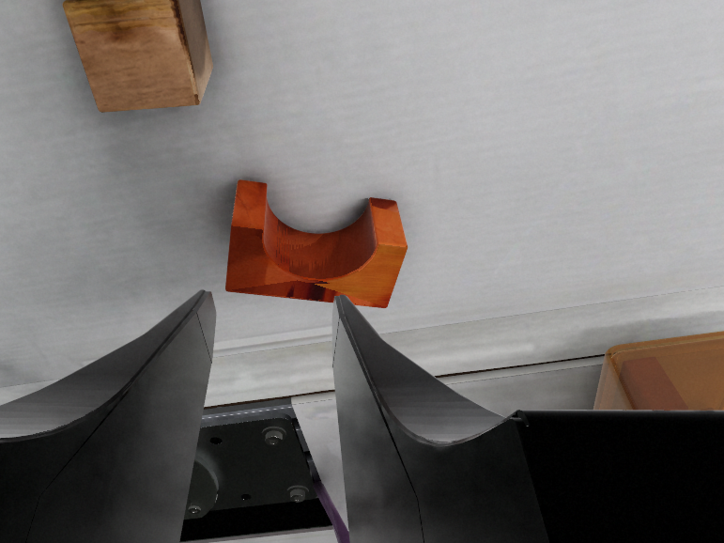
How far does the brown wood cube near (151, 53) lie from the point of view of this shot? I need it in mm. Approx. 146 mm
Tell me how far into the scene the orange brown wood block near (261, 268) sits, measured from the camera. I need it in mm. Approx. 193 mm
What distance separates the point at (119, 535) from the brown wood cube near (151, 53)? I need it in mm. Approx. 117 mm
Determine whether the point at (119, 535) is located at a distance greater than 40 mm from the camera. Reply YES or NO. YES
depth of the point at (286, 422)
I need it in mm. Approx. 279 mm
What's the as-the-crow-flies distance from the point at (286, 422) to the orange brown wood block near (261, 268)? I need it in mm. Approx. 115 mm
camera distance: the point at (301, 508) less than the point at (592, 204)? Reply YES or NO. NO
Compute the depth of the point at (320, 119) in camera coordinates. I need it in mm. Approx. 193 mm
